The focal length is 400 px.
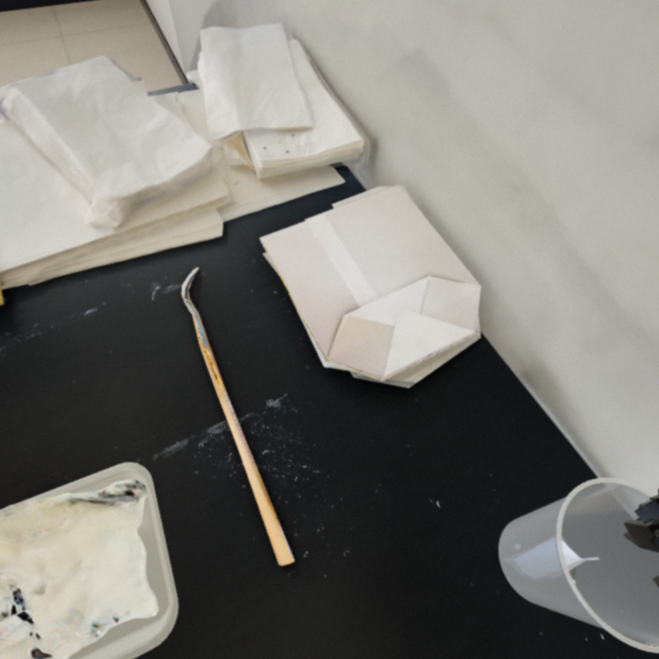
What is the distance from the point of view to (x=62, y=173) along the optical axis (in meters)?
0.468

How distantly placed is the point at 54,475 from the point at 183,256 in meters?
0.239

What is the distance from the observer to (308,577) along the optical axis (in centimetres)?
30.3

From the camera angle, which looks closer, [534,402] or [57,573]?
[57,573]

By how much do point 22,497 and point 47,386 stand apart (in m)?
0.093

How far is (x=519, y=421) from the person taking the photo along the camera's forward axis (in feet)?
1.231

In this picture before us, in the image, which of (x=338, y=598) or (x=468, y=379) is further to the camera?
(x=468, y=379)

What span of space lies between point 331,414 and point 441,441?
10.2cm

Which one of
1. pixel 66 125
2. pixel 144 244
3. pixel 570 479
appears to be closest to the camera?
pixel 570 479

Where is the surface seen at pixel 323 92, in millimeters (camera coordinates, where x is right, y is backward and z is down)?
(-8, -559, -332)

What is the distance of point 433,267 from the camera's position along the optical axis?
16.30 inches

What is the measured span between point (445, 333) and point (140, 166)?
0.373 m

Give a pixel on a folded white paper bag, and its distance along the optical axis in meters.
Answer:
[384, 304], 0.392 meters

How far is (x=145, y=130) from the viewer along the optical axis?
0.469 m

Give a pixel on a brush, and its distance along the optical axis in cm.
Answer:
[222,395], 35.9 cm

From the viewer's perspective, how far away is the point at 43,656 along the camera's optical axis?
0.269 m

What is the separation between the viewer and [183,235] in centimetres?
44.8

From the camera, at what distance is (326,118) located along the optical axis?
53.0 centimetres

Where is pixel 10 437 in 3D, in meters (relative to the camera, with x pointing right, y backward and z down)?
(-0.269, -0.337, 0.091)
